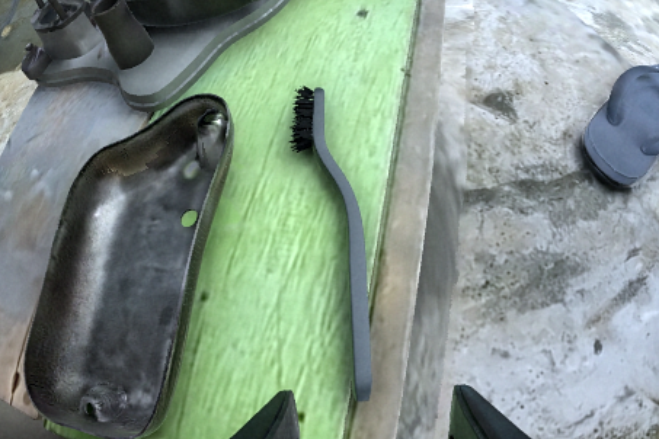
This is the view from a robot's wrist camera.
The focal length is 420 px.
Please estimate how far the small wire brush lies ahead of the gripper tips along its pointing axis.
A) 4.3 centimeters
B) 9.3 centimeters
B
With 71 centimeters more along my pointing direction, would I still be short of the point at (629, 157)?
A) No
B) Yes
A
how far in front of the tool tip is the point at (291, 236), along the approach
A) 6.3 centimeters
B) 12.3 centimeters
B
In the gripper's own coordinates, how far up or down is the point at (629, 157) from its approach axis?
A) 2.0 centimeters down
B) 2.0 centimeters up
B
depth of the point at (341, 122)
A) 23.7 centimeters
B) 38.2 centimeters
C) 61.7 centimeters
A
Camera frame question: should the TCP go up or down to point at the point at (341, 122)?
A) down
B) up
B
